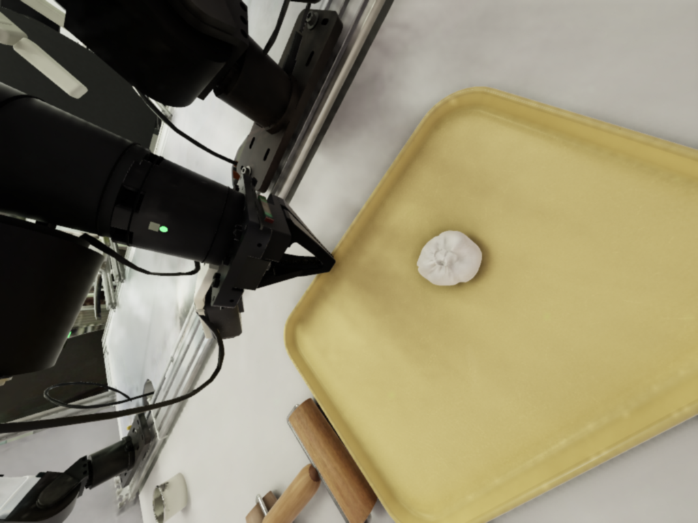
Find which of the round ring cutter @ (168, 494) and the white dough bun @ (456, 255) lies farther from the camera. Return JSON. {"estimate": "round ring cutter"}
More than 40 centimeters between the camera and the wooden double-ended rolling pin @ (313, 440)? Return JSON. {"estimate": false}
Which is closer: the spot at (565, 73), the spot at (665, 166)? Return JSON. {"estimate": "spot at (665, 166)"}
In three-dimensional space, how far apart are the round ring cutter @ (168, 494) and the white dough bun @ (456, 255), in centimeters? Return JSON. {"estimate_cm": 62.5}
